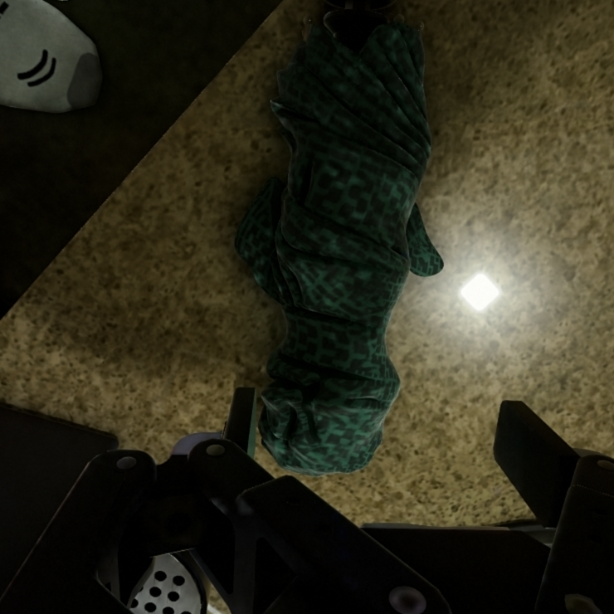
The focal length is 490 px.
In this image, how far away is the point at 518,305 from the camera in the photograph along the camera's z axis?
0.888 feet

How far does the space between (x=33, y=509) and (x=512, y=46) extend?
1.006 feet

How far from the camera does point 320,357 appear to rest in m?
0.222

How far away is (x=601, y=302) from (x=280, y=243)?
7.34 inches

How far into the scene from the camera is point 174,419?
0.282 meters

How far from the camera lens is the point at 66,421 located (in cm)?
28.0

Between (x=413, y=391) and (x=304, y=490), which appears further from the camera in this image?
(x=413, y=391)

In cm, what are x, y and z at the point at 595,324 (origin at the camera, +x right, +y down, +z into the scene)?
(16.2, 1.0, 27.5)

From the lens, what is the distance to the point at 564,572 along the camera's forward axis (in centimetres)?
7.6

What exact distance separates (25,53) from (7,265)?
177 millimetres

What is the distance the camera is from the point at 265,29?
23.1cm

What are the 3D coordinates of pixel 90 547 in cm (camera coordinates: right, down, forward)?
(-3.6, 4.0, 8.1)

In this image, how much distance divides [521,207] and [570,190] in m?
0.026

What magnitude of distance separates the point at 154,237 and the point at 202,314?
4.7 centimetres

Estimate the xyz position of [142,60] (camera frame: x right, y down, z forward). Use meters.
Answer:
(-0.134, -0.200, 0.399)

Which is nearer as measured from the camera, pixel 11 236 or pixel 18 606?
pixel 18 606

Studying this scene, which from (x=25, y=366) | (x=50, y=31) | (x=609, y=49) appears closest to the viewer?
(x=609, y=49)

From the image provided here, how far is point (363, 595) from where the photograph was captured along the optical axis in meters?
0.069

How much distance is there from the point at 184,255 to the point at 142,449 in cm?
11.9

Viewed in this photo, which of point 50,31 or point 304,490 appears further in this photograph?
point 50,31

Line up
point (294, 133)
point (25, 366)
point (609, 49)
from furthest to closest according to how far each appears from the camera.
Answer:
point (25, 366) → point (609, 49) → point (294, 133)

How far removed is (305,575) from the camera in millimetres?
76

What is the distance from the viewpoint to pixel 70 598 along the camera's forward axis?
70 millimetres
